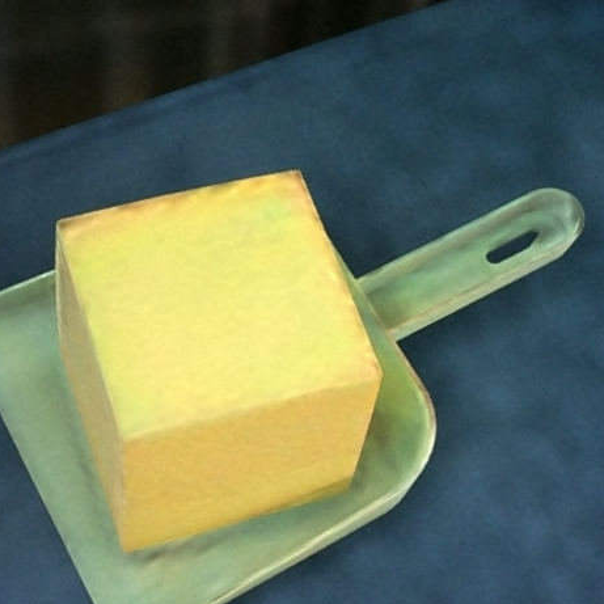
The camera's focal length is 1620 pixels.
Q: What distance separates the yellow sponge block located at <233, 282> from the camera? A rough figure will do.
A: The depth is 43 cm.
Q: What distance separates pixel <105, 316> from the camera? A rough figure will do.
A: The depth is 42 cm.
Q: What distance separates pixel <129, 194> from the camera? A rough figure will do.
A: The depth is 53 cm.
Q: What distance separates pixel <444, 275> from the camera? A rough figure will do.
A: The depth is 50 cm.
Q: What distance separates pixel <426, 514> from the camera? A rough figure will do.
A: The depth is 48 cm.
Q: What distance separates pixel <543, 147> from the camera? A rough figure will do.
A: The depth is 56 cm.
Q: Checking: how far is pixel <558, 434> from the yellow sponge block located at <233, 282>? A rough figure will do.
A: roughly 13 cm
